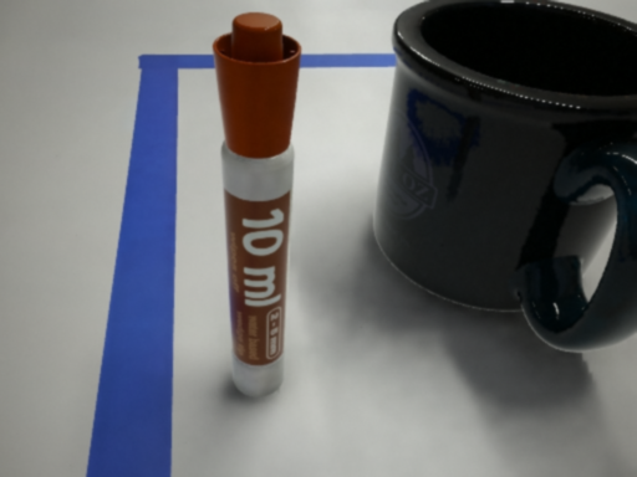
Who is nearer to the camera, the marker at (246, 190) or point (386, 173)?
the marker at (246, 190)

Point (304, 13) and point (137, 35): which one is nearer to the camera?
point (137, 35)

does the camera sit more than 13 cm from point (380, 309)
yes

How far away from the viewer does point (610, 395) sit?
19.1 cm

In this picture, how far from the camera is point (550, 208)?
18.0 cm

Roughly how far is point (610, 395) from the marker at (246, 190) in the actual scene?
15.0 cm

